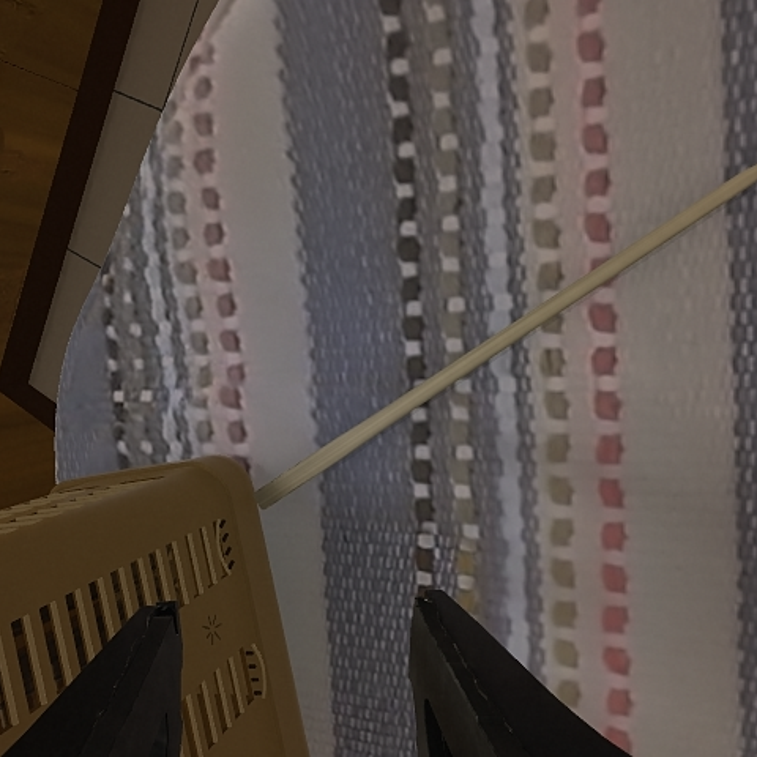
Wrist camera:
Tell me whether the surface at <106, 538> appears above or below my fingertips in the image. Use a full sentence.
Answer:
In the image, the surface at <106, 538> is above the fingertips.
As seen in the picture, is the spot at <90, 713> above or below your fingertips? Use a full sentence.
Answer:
In the picture, the spot at <90, 713> is below the fingertips.
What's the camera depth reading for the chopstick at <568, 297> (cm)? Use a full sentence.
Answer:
The chopstick has a depth from the camera of 20.0cm.
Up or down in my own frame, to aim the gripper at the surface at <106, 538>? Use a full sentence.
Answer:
For pointing at the surface at <106, 538>, the required vertical shift in the end effector's frame is down.
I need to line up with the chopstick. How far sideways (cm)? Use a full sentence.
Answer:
In the left-right direction, the chopstick is displaced from the claw by 8.6cm right.
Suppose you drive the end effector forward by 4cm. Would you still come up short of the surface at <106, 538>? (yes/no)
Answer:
yes
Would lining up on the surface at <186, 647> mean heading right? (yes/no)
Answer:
no
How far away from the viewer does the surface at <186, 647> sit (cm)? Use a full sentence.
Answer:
Looking through the camera, the surface at <186, 647> is about 20.8cm away.
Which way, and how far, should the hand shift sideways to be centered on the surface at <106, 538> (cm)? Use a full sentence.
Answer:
The off-center distance of the surface at <106, 538> from the gripper centerline is 5.2cm left.
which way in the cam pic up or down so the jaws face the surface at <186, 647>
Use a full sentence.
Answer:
To face the surface at <186, 647> head-on, the arm should shift in its camera frame down.
